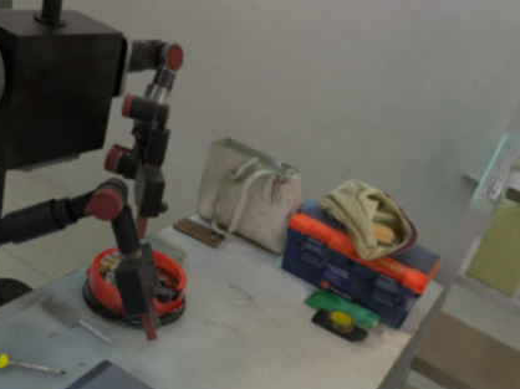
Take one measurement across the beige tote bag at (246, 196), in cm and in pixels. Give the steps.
True size ~ 25.1 cm
Edges: (233, 233), (263, 153)
Size in the image = sqrt((263 - 233)**2 + (233 - 153)**2) = 85 px
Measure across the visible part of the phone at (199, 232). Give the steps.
True size ~ 15.5 cm
Edges: (176, 221), (222, 244)
Size in the image = sqrt((222 - 176)**2 + (244 - 221)**2) = 51 px
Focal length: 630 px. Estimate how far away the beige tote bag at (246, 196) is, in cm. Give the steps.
Depth = focal length * true size / size in the image = 630 * 25.1 / 85 = 186.0 cm
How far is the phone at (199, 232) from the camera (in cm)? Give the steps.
Depth = focal length * true size / size in the image = 630 * 15.5 / 51 = 191.5 cm
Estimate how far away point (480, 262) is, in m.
1.94
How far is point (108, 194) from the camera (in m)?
1.08
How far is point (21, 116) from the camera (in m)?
1.32
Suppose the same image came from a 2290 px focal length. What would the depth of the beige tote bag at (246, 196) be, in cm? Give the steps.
Depth = focal length * true size / size in the image = 2290 * 25.1 / 85 = 676.2 cm
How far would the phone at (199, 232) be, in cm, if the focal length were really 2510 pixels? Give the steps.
Depth = focal length * true size / size in the image = 2510 * 15.5 / 51 = 762.8 cm
